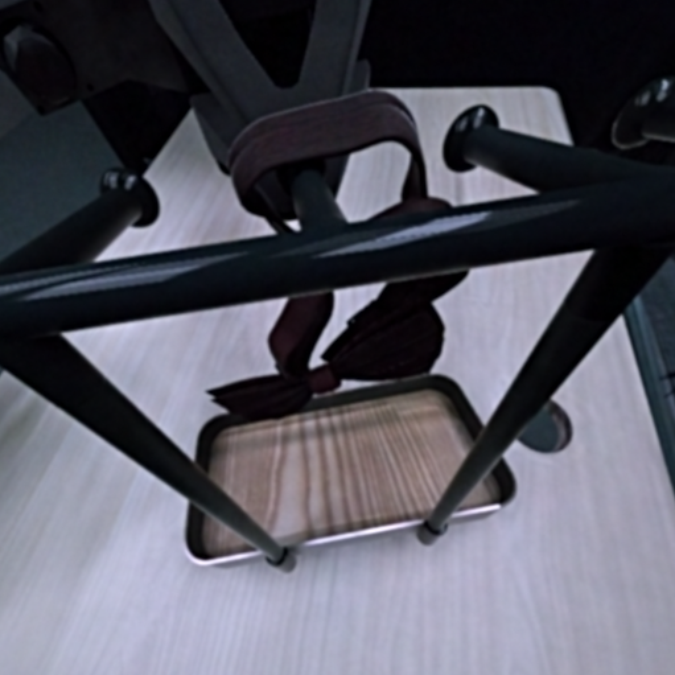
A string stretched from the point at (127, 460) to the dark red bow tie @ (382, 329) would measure 248 mm.
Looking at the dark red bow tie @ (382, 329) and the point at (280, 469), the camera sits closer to the dark red bow tie @ (382, 329).
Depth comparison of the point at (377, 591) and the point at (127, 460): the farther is the point at (127, 460).
